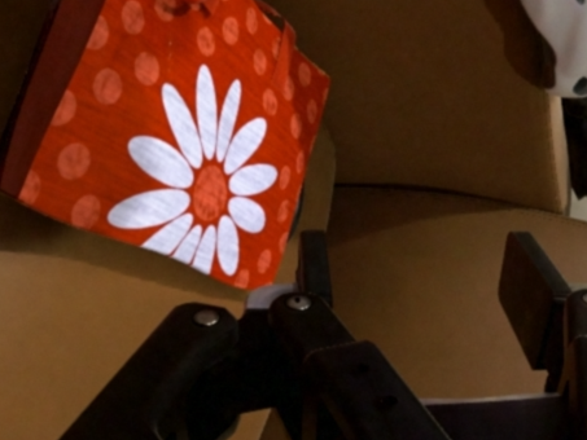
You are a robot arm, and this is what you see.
[request] I'd like the distance from the camera to the red bag seen at (213,117).
A: 19.0 cm
B: 40.0 cm
C: 4.3 cm
D: 9.0 cm
[reply] B
[request] Any idea how far the red bag seen at (213,117) is from the spot at (331,339)?
A: 72.3 cm
B: 47.3 cm
C: 30.9 cm
D: 20.2 cm
[reply] C
[request] I want to know how far the spot at (84,216) is from the camera.
A: 10.0 cm
B: 18.0 cm
C: 5.5 cm
D: 32.4 cm
[reply] D
